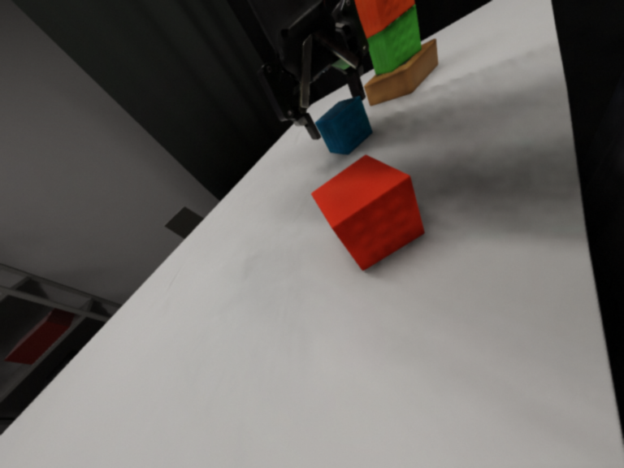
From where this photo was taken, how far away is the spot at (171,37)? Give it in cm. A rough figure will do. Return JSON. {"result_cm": 68}
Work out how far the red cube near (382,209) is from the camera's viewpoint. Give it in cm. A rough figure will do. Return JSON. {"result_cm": 11}
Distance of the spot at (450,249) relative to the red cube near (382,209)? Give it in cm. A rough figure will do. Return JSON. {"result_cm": 5}
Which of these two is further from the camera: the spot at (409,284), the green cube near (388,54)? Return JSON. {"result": "green cube near (388,54)"}
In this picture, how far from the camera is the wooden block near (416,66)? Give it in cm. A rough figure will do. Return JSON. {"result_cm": 29}
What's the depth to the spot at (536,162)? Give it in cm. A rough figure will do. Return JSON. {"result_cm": 13}
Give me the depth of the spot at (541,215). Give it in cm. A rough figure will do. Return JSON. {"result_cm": 11}
